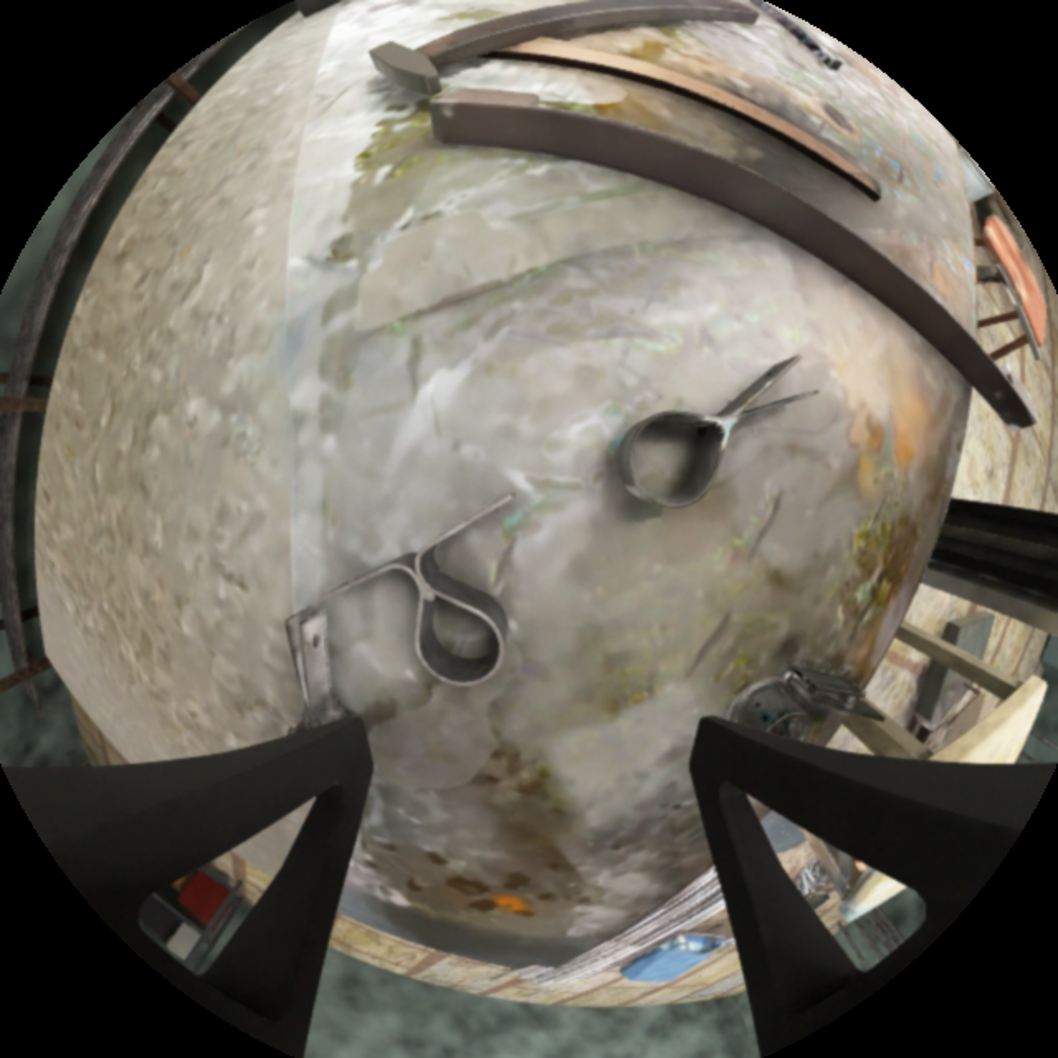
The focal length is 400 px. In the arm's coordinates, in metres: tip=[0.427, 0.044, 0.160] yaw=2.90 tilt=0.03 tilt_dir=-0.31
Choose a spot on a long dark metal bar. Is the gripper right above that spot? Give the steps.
Long dark metal bar: at (756, 202)
Where the gripper would land: (538, 593)
Error right in the picture ≈ 0.111 m
Error up in the picture ≈ 0.198 m
Picture right, in the arm's axes = (cos(yaw), sin(yaw)) = (cos(2.90), sin(2.90)) = (-0.971, 0.239)
Picture up, in the arm's axes = (-sin(yaw), cos(yaw)) = (-0.239, -0.971)
Move = error right × picture right + error up × picture up = 0.111 × (-0.971, 0.239) + 0.198 × (-0.239, -0.971) = (-0.155, -0.166) m
Goal = tip + move = (0.427, 0.044) + (-0.155, -0.166) = (0.272, -0.122) m
Distance to move = √((-0.155)² + (-0.166)²) = 0.227 m
Lined up (within 0.02 m)? 0.227 ≥ 0.02, so no
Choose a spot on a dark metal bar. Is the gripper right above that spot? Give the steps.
Dark metal bar: at (433, 90)
Where the gripper would land: (538, 593)
Error right in the picture ≈ -0.058 m
Error up in the picture ≈ 0.283 m
Picture right, in the arm's axes = (cos(yaw), sin(yaw)) = (cos(2.90), sin(2.90)) = (-0.971, 0.239)
Picture up, in the arm's axes = (-sin(yaw), cos(yaw)) = (-0.239, -0.971)
Move = error right × picture right + error up × picture up = -0.058 × (-0.971, 0.239) + 0.283 × (-0.239, -0.971) = (-0.011, -0.289) m
Goal = tip + move = (0.427, 0.044) + (-0.011, -0.289) = (0.416, -0.245) m
Distance to move = √((-0.011)² + (-0.289)²) = 0.289 m
Lined up (within 0.02 m)? 0.289 ≥ 0.02, so no
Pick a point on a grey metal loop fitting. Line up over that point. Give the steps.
Grey metal loop fitting: at (308, 625)
Where the gripper would land: (538, 593)
Error right in the picture ≈ -0.107 m
Error up in the picture ≈ -0.015 m
Picture right, in the arm's axes = (cos(yaw), sin(yaw)) = (cos(2.90), sin(2.90)) = (-0.971, 0.239)
Picture up, in the arm's axes = (-sin(yaw), cos(yaw)) = (-0.239, -0.971)
Move = error right × picture right + error up × picture up = -0.107 × (-0.971, 0.239) + (-0.015) × (-0.239, -0.971) = (0.107, -0.011) m
Goal = tip + move = (0.427, 0.044) + (0.107, -0.011) = (0.534, 0.033) m
Distance to move = √(0.107² + (-0.011)²) = 0.108 m
Already lined up (within 0.02 m)? 0.108 ≥ 0.02, so no
